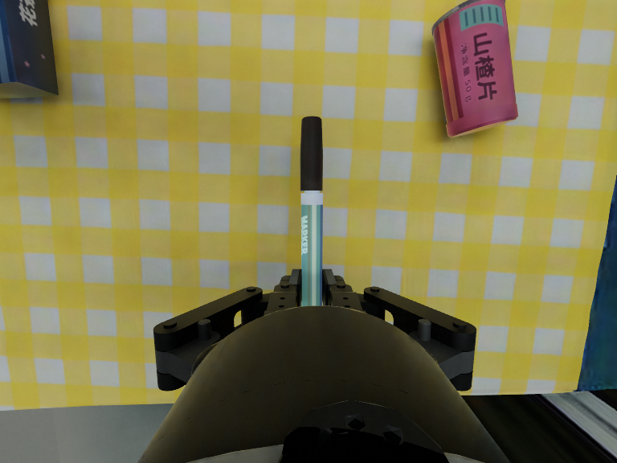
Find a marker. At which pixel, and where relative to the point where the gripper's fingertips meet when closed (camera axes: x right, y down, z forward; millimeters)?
(311, 250), offset (-1, -25, -6)

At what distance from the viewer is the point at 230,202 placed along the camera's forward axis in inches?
10.52

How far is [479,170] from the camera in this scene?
264mm

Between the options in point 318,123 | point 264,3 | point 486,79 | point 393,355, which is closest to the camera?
point 393,355

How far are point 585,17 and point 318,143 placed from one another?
273 mm

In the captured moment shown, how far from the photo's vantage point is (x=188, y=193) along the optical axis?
266 millimetres

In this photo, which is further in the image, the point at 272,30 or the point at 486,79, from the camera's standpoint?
the point at 272,30

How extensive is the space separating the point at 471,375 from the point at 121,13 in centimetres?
35.7

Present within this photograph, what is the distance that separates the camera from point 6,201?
266 millimetres

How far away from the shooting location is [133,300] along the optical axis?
0.280 meters

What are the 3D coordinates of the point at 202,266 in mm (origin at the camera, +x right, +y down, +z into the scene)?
(-103, 34, 275)

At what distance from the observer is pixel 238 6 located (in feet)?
0.803

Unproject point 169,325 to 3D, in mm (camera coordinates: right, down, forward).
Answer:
(-55, 37, 112)

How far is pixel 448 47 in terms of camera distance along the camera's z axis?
0.216 metres

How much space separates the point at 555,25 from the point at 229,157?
1.011 ft

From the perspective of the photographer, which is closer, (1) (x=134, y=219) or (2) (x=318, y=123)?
(2) (x=318, y=123)

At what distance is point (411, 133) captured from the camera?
25.9cm

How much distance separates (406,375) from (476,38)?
9.73 inches
